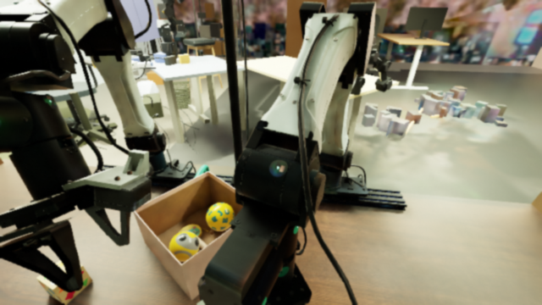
**which one is more distant the spot at pixel x=314, y=196 or the yellow ball at pixel x=215, y=218
Answer in JSON.**
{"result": "yellow ball at pixel x=215, y=218"}

**closer to camera: the spot at pixel x=419, y=248 or the spot at pixel x=69, y=137? Answer in JSON.**
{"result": "spot at pixel x=69, y=137"}

**Range to the spot at pixel x=37, y=253? In mm, please. Answer in JSON.**
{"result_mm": 249}

